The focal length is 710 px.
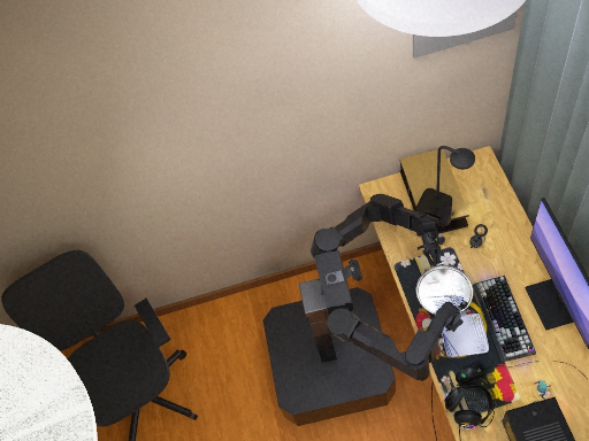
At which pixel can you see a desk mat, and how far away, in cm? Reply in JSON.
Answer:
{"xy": [441, 364], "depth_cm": 305.0}

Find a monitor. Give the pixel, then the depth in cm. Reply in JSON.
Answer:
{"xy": [570, 292], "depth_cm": 287.3}

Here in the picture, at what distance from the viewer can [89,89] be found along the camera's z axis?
2.656 meters

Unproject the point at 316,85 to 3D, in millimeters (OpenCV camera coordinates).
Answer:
(94, -565, 2952)

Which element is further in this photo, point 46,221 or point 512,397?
point 46,221

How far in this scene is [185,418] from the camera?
12.679ft

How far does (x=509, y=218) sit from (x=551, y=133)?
582 millimetres

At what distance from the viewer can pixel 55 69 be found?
8.341 ft

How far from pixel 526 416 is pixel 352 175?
4.640 ft

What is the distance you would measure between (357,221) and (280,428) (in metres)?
1.274

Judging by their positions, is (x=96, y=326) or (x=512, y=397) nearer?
(x=512, y=397)

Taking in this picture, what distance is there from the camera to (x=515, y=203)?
341.2cm

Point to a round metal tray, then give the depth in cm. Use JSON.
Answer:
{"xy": [449, 281], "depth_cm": 324.3}

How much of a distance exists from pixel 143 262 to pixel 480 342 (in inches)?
69.28

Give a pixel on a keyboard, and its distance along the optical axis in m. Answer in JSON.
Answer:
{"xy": [495, 300], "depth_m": 3.135}

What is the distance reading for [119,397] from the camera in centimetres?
347.1

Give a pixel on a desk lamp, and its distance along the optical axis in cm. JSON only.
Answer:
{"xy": [434, 199], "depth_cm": 332.4}

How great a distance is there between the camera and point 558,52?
2694 mm

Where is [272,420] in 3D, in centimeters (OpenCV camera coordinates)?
(-12.0, 107.7, 379.0)

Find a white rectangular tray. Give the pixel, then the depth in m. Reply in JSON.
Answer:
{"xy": [469, 346], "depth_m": 3.071}

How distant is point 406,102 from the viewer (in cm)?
319.2

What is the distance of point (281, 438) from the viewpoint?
373.5cm

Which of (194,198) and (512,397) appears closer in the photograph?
(512,397)
